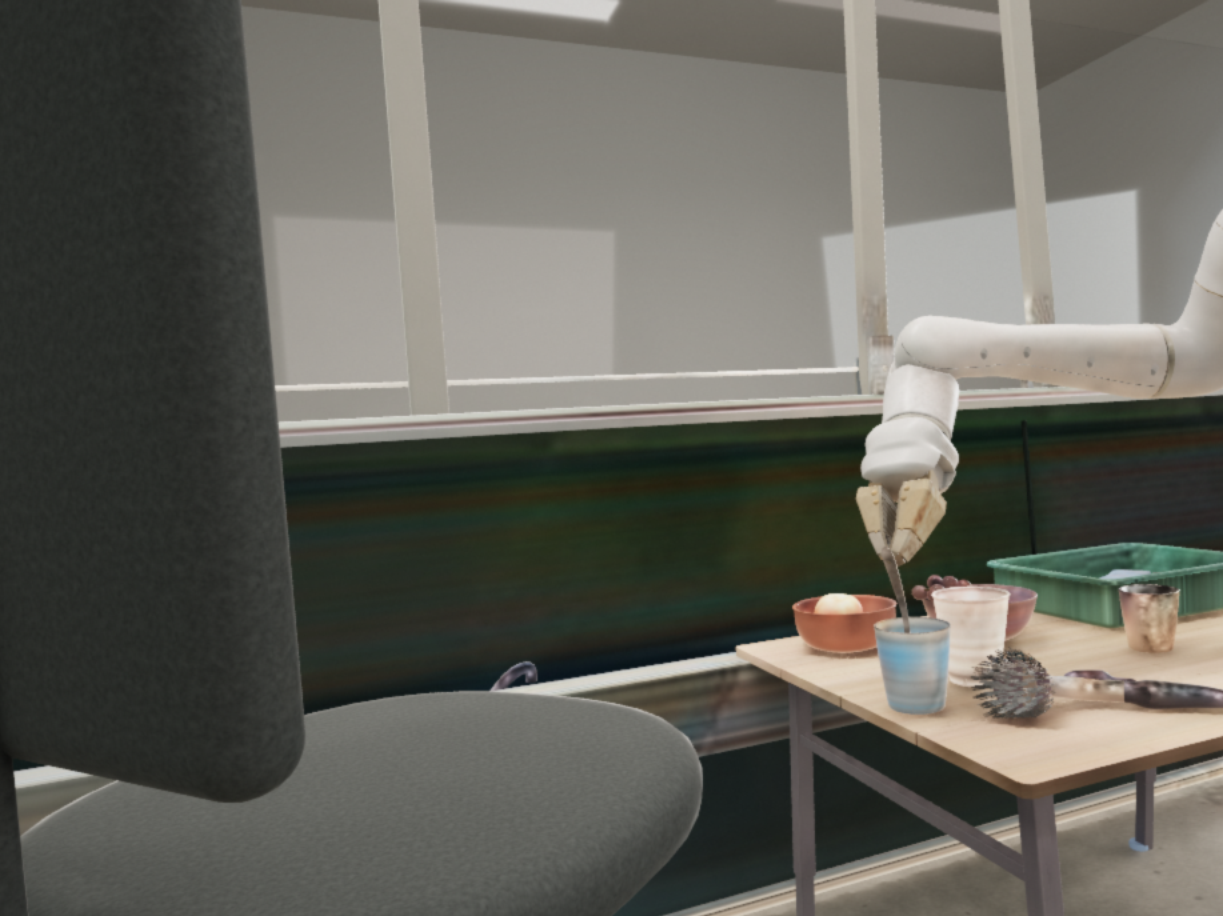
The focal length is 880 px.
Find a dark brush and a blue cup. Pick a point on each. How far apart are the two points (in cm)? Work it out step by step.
Dark brush: pixel (1015, 687), depth ~ 91.7 cm
Blue cup: pixel (919, 676), depth ~ 92.5 cm
Difference in the image plane ~ 9.9 cm
Depth difference = 92.5 - 91.7 = 0.8 cm
Distance = sqrt(difference in the image plane**2 + depth difference**2) = sqrt(9.9**2 + 0.8**2) = 9.9 cm
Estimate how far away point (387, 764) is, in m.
0.698
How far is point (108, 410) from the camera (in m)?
0.364
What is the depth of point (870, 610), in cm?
129.4
